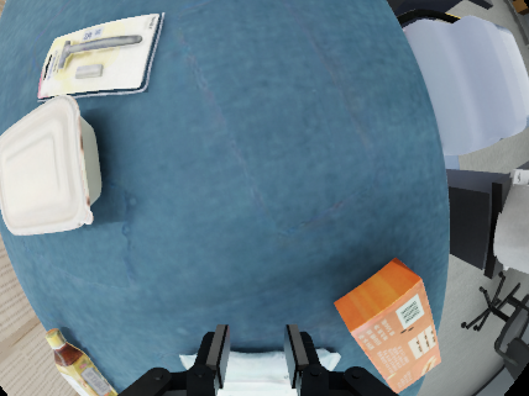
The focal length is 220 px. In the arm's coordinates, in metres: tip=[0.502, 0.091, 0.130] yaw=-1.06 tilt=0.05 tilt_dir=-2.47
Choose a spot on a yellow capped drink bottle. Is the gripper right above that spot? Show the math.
Yellow capped drink bottle: pixel (87, 373)
Where the gripper would land: (255, 268)
Offset right in the picture ≈ -0.284 m
Offset up in the picture ≈ -0.232 m
Picture right, in the arm's axes = (cos(yaw), sin(yaw)) = (cos(-1.06), sin(-1.06)) = (0.489, -0.872)
Picture up, in the arm's axes = (-sin(yaw), cos(yaw)) = (0.872, 0.489)
Move = offset right · picture right + offset up · picture up = -0.284 · (0.489, -0.872) + (-0.232) · (0.872, 0.489) = (-0.341, 0.134) m
New position = tip + move = (0.502, 0.091) + (-0.341, 0.134) = (0.161, 0.225) m
Length of the move = √((-0.341)² + 0.134²) = 0.366 m
Lined up (within 0.02 m)? 0.366 ≥ 0.02, so no
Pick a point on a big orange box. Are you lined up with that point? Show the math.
Big orange box: pixel (406, 336)
Where the gripper would land: (255, 268)
Offset right in the picture ≈ 0.167 m
Offset up in the picture ≈ -0.080 m
Picture right, in the arm's axes = (cos(yaw), sin(yaw)) = (cos(-1.06), sin(-1.06)) = (0.489, -0.872)
Picture up, in the arm's axes = (-sin(yaw), cos(yaw)) = (0.872, 0.489)
Move = offset right · picture right + offset up · picture up = 0.167 · (0.489, -0.872) + (-0.080) · (0.872, 0.489) = (0.012, -0.185) m
New position = tip + move = (0.502, 0.091) + (0.012, -0.185) = (0.514, -0.094) m
Length of the move = √(0.012² + (-0.185)²) = 0.185 m
Lined up (within 0.02 m)? 0.185 ≥ 0.02, so no
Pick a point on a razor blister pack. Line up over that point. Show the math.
Razor blister pack: pixel (99, 47)
Where the gripper would land: (255, 268)
Offset right in the picture ≈ -0.176 m
Offset up in the picture ≈ 0.241 m
Picture right, in the arm's axes = (cos(yaw), sin(yaw)) = (cos(-1.06), sin(-1.06)) = (0.489, -0.872)
Picture up, in the arm's axes = (-sin(yaw), cos(yaw)) = (0.872, 0.489)
Move = offset right · picture right + offset up · picture up = -0.176 · (0.489, -0.872) + 0.241 · (0.872, 0.489) = (0.124, 0.271) m
New position = tip + move = (0.502, 0.091) + (0.124, 0.271) = (0.626, 0.362) m
Length of the move = √(0.124² + 0.271²) = 0.298 m
Lined up to begin with (within 0.02 m)? 0.298 ≥ 0.02, so no
